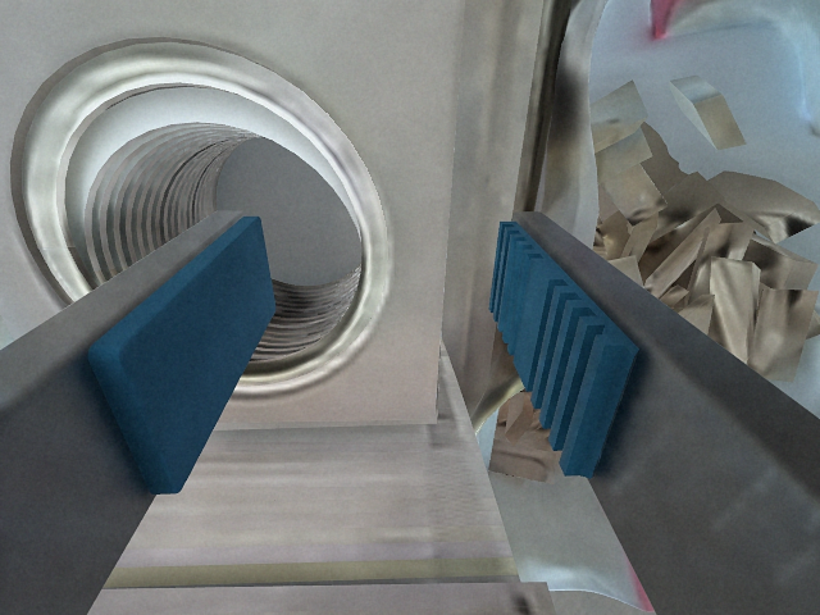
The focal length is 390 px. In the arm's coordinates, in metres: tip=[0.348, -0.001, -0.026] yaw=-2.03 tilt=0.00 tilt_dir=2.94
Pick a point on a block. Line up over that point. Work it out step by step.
Block: pixel (786, 346)
Going straight down, the gripper lands at: (384, 229)
Gap right in the picture ≈ 0.324 m
Gap up in the picture ≈ -0.144 m
Picture right, in the arm's axes = (cos(yaw), sin(yaw)) = (cos(-2.03), sin(-2.03)) = (-0.443, -0.896)
Picture up, in the arm's axes = (-sin(yaw), cos(yaw)) = (0.896, -0.443)
Move = gap right * picture right + gap up * picture up = 0.324 * (-0.443, -0.896) + (-0.144) * (0.896, -0.443) = (-0.273, -0.227) m
Target = tip + move = (0.348, -0.001) + (-0.273, -0.227) = (0.075, -0.228) m
Distance to move = sqrt((-0.273)^2 + (-0.227)^2) = 0.355 m
Lined up before the move (within 0.02 m)? 0.355 >= 0.02, so no
